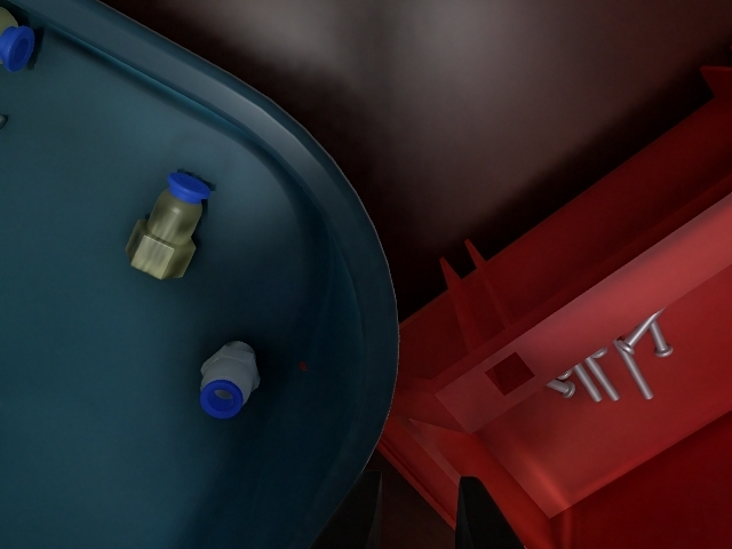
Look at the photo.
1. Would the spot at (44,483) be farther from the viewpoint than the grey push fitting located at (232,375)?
yes
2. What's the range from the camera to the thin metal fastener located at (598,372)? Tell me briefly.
Depth: 0.180 m.
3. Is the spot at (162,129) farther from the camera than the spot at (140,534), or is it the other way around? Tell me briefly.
The spot at (140,534) is farther.
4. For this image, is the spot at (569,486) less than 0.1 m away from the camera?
no
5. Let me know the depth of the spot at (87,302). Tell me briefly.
It's 0.174 m away.
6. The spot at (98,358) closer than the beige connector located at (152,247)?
no
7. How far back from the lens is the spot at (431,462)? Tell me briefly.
Depth: 0.163 m.
